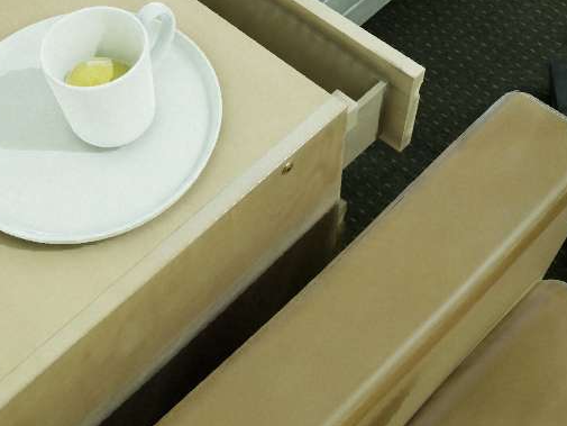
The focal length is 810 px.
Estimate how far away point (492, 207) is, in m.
0.70
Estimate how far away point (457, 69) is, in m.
1.65
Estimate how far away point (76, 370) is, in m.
0.67
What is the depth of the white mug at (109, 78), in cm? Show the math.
Physical span ~ 12.2 cm
Endpoints: (104, 6), (114, 145)
Span in the image = sqrt((114 - 104)**2 + (145 - 6)**2) = 139 px
Depth = focal length * physical span / span in the image = 810 * 12.2 / 139 = 71.1 cm
